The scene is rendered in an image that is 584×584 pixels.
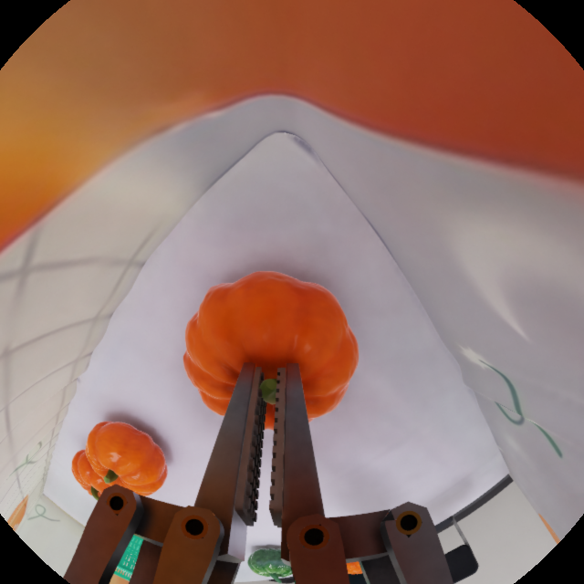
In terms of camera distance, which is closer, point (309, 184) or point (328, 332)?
point (328, 332)

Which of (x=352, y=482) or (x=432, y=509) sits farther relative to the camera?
(x=432, y=509)

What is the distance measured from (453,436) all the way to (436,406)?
64 millimetres

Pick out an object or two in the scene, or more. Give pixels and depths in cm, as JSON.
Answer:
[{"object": "green pumpkin", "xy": [276, 569], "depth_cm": 21.3}, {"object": "orange pumpkin", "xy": [144, 468], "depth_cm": 14.8}]

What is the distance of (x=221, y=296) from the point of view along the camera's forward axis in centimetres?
10.1

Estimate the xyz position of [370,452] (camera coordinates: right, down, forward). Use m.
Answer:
(0.073, 0.148, 0.194)

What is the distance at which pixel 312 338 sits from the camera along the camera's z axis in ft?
0.31

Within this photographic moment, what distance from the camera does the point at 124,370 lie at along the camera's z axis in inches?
6.77

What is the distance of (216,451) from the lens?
5.6 cm

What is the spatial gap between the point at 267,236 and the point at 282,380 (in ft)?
0.30

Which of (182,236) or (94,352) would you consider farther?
(94,352)

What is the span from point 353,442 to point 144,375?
18.5 centimetres

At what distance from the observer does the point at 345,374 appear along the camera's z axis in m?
0.10

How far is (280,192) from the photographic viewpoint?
0.14m

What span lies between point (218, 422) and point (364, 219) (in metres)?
0.19

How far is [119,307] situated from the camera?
159mm

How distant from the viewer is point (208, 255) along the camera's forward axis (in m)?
0.15

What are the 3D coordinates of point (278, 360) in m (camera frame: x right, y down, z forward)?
(-0.005, 0.026, 0.094)
